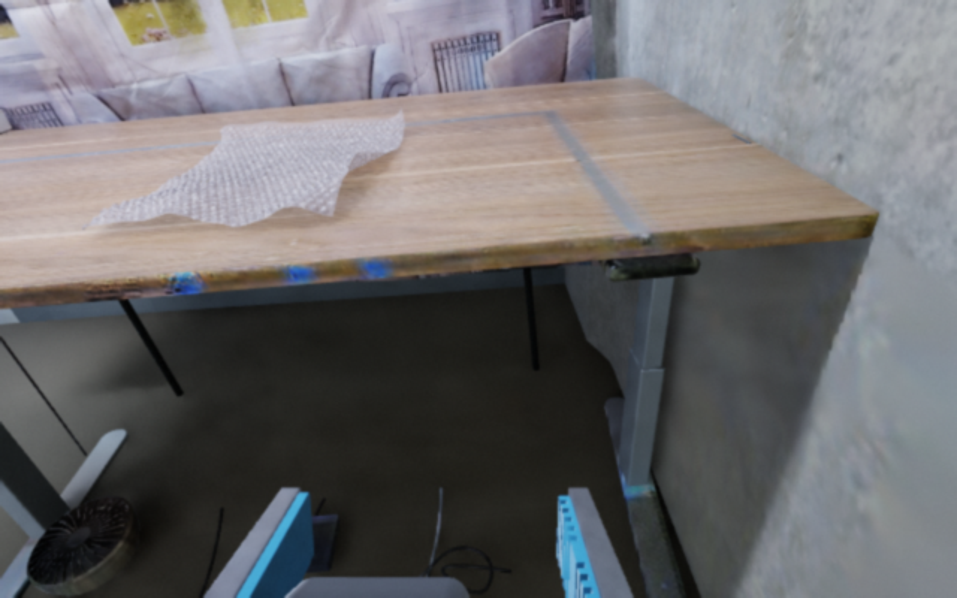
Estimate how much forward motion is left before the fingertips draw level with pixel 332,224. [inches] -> About 15.5 in, forward only.
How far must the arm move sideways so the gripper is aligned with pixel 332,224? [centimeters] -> It comes to 13.7 cm left.
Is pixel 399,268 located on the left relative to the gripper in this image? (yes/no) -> Yes.
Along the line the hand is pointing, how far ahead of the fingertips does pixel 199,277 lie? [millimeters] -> Roughly 322 mm ahead of the tips.
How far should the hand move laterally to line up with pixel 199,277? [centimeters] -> Roughly 24.1 cm left for pixel 199,277.
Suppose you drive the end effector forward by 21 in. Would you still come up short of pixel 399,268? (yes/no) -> No.
